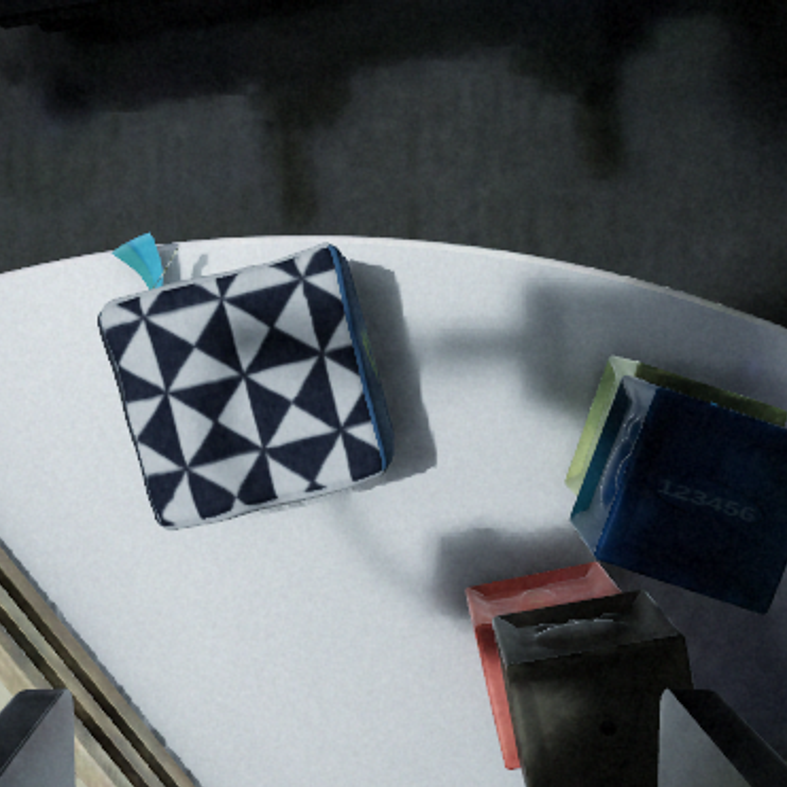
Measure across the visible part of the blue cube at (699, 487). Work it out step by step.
Real span ≈ 5.4 cm
Opposite edges: (667, 582), (727, 407)
Span in pixels = √((727 - 667)² + (582 - 407)²) = 185 px
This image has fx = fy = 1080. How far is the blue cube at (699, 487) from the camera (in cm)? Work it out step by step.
Depth = focal length · real span / span in pixels = 1080 · 5.4 / 185 = 31.5 cm
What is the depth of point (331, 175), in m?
1.15
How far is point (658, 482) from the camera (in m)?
0.32
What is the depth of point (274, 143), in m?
1.15
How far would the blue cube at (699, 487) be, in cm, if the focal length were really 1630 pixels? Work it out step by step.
Depth = focal length · real span / span in pixels = 1630 · 5.4 / 185 = 47.6 cm
